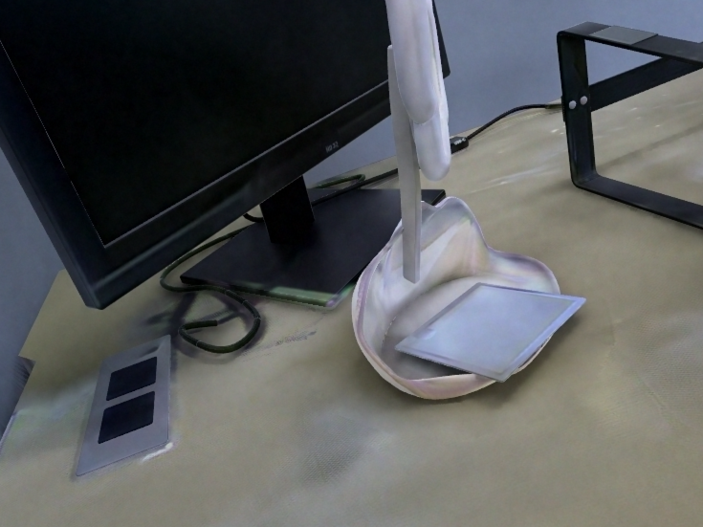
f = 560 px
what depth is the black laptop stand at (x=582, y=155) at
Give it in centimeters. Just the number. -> 51.6
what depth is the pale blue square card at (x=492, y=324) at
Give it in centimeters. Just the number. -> 36.0
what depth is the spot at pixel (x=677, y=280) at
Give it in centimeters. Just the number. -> 37.6
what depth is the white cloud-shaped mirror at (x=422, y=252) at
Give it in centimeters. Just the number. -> 41.2
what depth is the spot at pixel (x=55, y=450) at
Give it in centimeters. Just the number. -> 37.4
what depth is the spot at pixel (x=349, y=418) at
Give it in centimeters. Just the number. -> 33.6
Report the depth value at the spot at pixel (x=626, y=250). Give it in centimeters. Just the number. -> 42.0
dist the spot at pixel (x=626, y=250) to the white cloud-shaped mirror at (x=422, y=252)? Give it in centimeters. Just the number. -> 14.7
